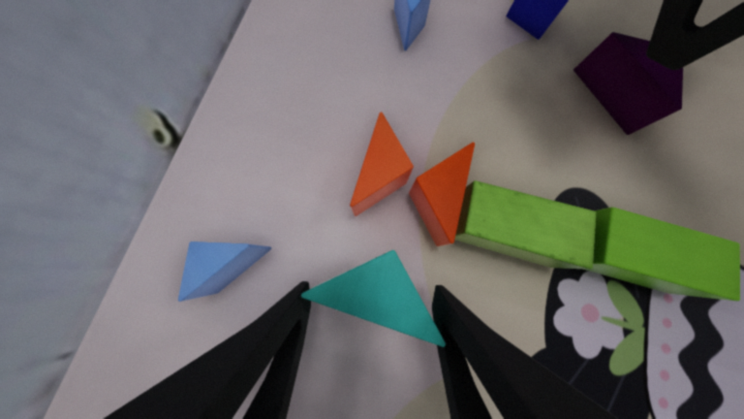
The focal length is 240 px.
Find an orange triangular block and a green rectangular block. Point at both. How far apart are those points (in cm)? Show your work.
Orange triangular block: pixel (439, 209), depth ≈ 11.8 cm
Green rectangular block: pixel (570, 234), depth ≈ 11.5 cm
Difference in the image plane ≈ 6.2 cm
Depth difference = 11.8 − 11.5 = 0.3 cm
Distance = √(difference in the image plane² + depth difference²) = √(6.2² + 0.3²) = 6.2 cm
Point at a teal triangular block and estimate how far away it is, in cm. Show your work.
Location: (377, 292)
Opposite edges: (372, 321), (396, 253)
Apparent size = √((396 − 372)² + (321 − 253)²) = 72 px
True size ≈ 2.6 cm
Distance = focal length × true size ÷ apparent size = 240 × 2.6 ÷ 72 = 8.7 cm
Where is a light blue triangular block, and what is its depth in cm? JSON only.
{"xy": [229, 260], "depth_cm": 11.3}
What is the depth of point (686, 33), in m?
0.097
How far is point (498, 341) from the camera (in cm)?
6.6
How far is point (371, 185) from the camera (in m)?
0.120
